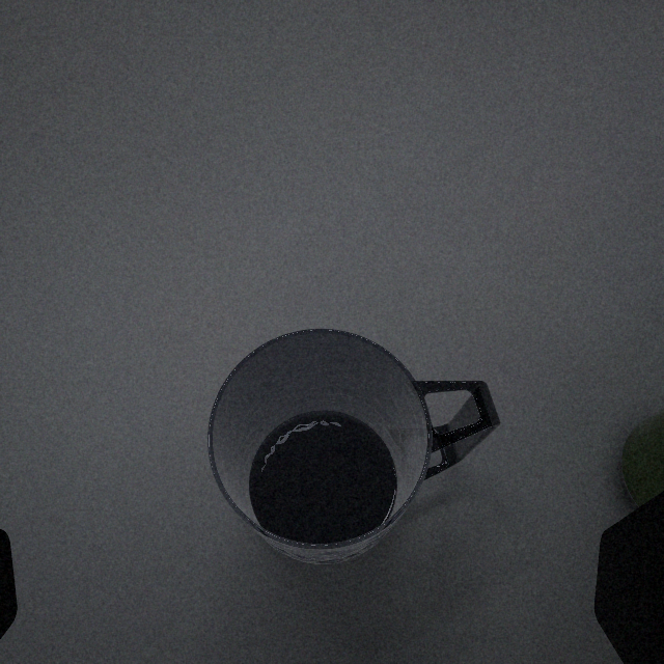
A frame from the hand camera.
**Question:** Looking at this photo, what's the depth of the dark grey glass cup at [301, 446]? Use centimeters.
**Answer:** 31.9

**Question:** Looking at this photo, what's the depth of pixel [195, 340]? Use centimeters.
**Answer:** 34.6

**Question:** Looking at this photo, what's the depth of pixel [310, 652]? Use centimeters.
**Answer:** 28.9

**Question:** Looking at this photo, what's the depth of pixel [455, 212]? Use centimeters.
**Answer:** 37.7

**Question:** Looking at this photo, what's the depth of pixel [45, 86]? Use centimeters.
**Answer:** 41.3

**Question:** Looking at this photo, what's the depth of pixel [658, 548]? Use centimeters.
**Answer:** 6.7

